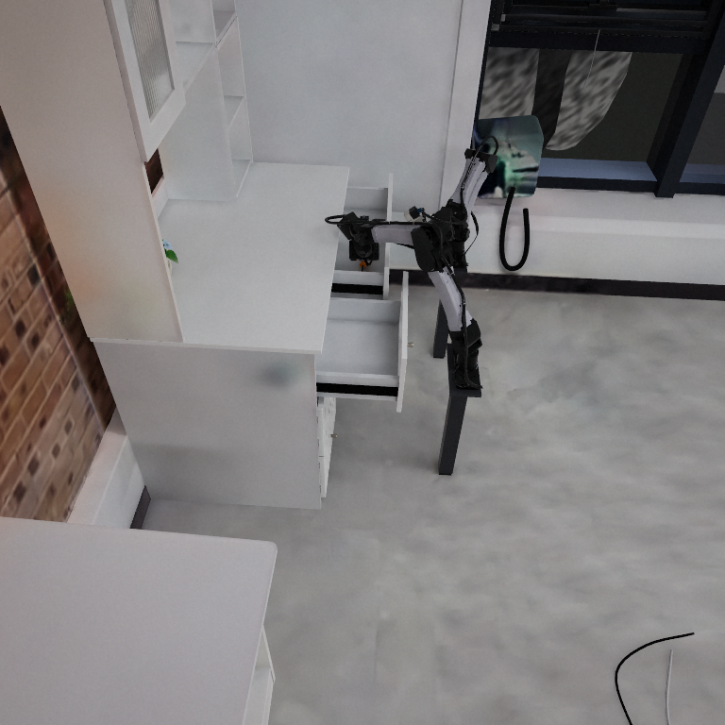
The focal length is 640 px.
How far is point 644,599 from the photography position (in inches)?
79.90

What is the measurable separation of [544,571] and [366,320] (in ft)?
3.288

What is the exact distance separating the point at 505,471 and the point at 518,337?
2.511ft

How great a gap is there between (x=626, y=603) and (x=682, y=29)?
87.20 inches

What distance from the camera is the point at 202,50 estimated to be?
1819 mm

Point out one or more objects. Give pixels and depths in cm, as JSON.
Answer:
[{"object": "white cabinet door", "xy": [160, 74], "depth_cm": 141.4}]

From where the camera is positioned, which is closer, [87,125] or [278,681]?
[87,125]

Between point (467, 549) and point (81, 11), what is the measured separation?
5.945ft

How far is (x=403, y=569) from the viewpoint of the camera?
6.842 ft

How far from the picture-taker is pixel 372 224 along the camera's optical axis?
1.940 m

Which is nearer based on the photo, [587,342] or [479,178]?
[479,178]

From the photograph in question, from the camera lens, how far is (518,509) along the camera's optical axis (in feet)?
7.411

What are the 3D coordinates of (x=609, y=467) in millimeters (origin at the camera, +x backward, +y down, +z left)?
(-2397, 393, -922)

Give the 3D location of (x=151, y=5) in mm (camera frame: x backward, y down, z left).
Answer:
(-1343, -747, 441)

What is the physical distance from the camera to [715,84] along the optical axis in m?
2.663

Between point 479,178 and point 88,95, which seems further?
point 479,178

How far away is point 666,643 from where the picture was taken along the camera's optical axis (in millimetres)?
1933

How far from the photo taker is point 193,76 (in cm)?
169.7
